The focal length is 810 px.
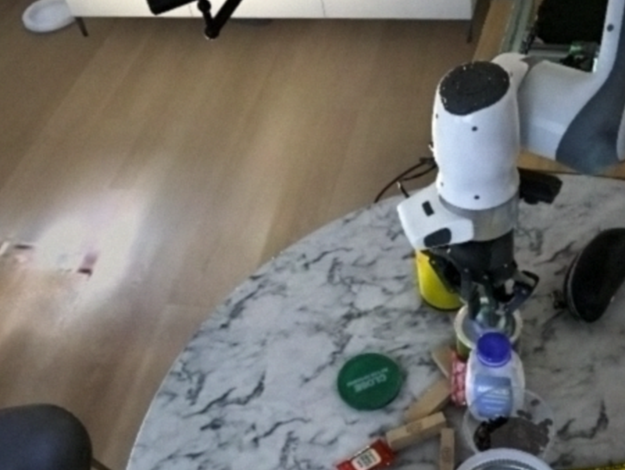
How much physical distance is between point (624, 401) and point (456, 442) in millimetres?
216

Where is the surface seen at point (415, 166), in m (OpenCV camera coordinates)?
(0.316, -0.210, 2.463)

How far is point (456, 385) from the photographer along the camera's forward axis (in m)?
1.02

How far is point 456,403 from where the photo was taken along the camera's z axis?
101.9cm

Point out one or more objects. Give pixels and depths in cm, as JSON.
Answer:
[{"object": "wooden block", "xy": [439, 401], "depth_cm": 102.4}, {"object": "black oval case", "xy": [585, 303], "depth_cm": 104.8}, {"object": "green lid", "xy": [371, 370], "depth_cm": 108.3}, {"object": "clear plastic cup", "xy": [535, 431], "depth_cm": 85.6}]

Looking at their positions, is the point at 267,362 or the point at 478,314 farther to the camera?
the point at 267,362

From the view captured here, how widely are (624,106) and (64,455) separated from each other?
110.4cm

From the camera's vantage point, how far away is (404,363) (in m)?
1.09

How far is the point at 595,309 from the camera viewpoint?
104.8 centimetres

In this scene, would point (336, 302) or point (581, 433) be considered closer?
point (581, 433)

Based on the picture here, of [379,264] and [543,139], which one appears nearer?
[543,139]

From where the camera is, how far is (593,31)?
5.089ft

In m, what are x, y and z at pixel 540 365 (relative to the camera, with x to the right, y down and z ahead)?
(0.299, 0.170, 1.051)

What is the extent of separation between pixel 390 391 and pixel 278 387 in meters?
0.15

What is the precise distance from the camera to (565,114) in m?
0.79

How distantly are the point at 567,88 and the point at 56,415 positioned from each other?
1087 millimetres

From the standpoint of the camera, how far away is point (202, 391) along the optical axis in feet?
3.66

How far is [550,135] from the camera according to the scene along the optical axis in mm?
809
